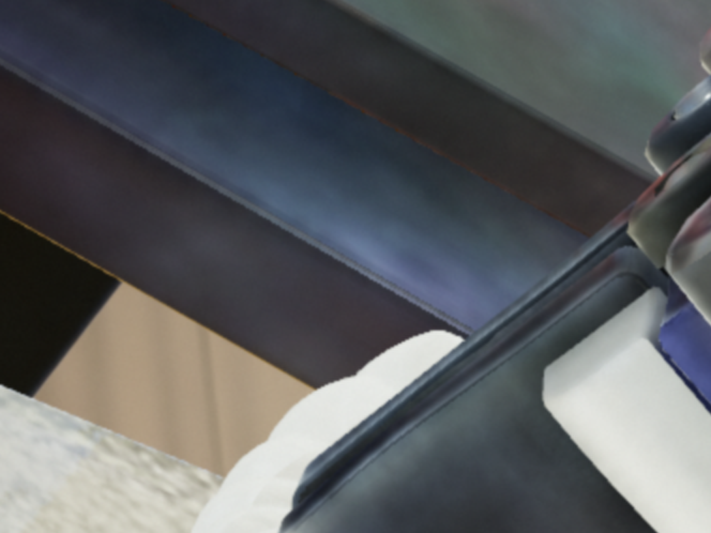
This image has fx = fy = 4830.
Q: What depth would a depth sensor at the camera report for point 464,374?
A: 36.4 cm
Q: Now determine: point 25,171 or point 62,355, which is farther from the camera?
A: point 62,355
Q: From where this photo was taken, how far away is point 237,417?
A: 228.6 cm
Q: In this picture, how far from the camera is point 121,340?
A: 227.7 cm
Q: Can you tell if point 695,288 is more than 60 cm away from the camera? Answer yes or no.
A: no
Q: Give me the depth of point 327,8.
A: 67.5 cm
